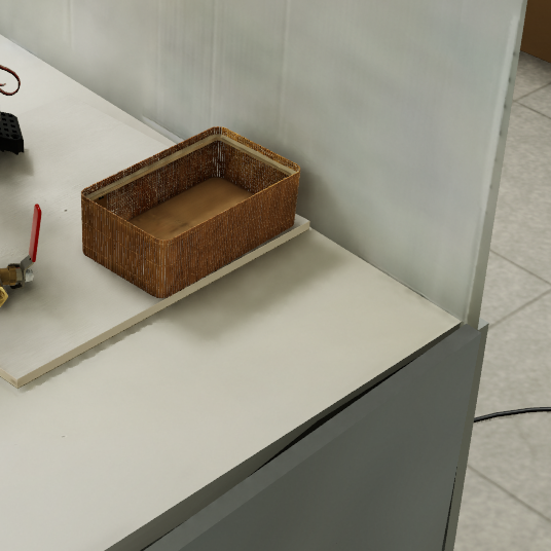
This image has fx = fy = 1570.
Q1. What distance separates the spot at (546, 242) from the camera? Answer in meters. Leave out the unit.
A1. 3.02

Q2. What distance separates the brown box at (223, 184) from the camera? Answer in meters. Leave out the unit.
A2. 1.67

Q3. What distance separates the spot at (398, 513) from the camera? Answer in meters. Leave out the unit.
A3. 1.55

